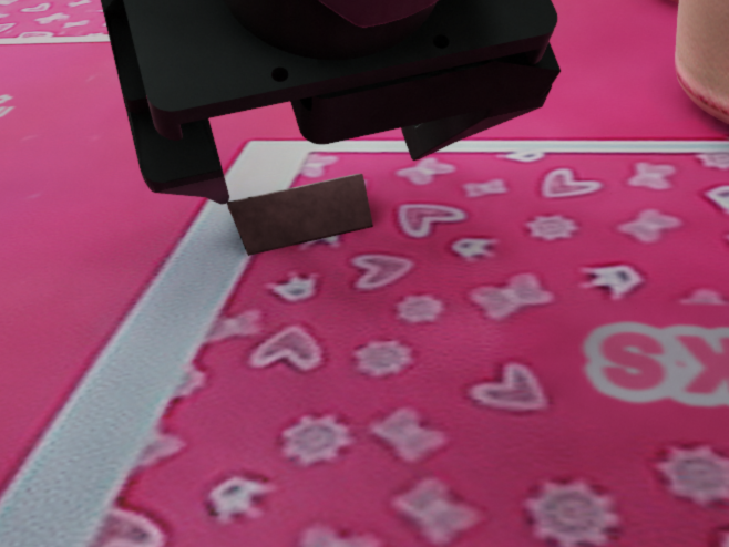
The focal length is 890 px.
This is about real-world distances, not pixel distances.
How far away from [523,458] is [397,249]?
99 millimetres

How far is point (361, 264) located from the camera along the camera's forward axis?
0.282 meters

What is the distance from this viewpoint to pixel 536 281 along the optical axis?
0.870ft

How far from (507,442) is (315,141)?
3.55 inches

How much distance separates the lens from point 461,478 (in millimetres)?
203

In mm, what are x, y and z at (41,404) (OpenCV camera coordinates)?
(-87, 35, 238)

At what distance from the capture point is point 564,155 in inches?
13.07

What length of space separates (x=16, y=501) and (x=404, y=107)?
0.136 m

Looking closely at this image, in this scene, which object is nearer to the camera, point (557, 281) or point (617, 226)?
point (557, 281)

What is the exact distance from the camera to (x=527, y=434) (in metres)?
0.212

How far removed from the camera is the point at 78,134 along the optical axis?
39.3 centimetres

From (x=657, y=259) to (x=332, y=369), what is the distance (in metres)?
0.106

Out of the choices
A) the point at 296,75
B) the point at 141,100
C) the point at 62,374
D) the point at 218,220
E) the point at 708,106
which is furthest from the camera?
the point at 708,106

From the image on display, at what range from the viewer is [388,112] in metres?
0.231

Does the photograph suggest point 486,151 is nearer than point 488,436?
No

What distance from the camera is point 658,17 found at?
1.474 ft

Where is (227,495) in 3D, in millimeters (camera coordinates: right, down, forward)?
(-32, 51, 205)

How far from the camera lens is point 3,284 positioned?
29.2 cm

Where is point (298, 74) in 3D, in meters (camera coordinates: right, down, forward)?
(-0.015, -0.047, 0.208)

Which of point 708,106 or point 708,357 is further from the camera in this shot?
point 708,106

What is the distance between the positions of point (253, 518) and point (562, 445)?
73 mm

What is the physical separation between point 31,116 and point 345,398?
0.263m

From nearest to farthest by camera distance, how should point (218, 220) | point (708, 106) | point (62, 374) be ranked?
point (62, 374) < point (218, 220) < point (708, 106)
